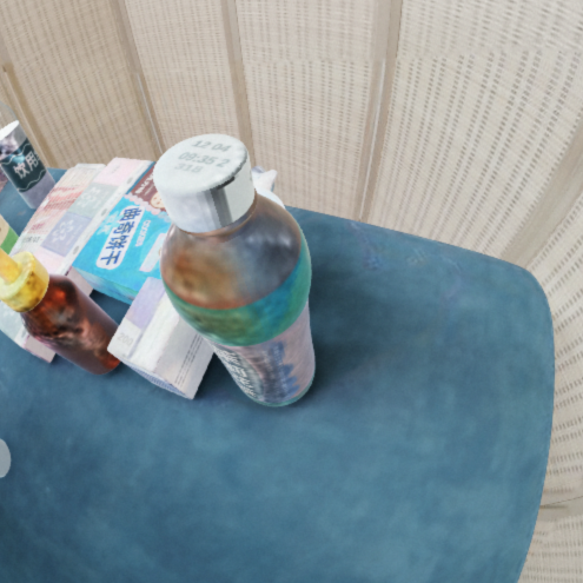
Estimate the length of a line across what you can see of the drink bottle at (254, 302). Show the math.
Physical size ≈ 4.9 cm
Endpoints: (193, 328), (310, 279)
Apparent size = √((310 − 193)² + (328 − 279)²) = 127 px
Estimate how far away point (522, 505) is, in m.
0.151
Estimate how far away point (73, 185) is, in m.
0.376
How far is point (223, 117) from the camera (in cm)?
108.4
